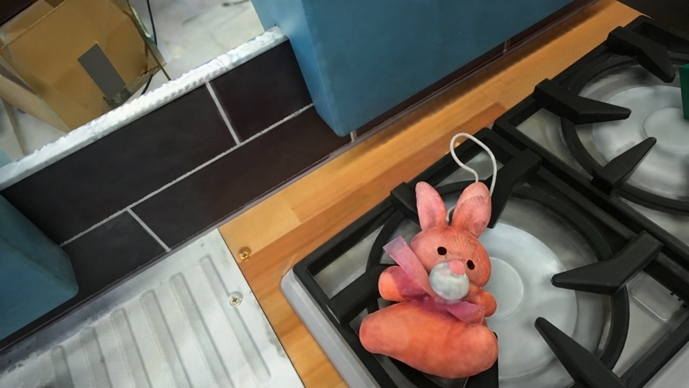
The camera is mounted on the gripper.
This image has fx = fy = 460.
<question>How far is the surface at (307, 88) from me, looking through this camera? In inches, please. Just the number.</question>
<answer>9.9</answer>
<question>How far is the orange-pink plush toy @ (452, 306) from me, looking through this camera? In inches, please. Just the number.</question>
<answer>7.3</answer>
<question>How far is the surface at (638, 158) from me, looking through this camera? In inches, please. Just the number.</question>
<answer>9.0</answer>
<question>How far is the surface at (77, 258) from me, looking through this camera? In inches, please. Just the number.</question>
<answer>9.6</answer>
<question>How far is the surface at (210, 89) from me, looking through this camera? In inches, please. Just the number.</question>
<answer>8.6</answer>
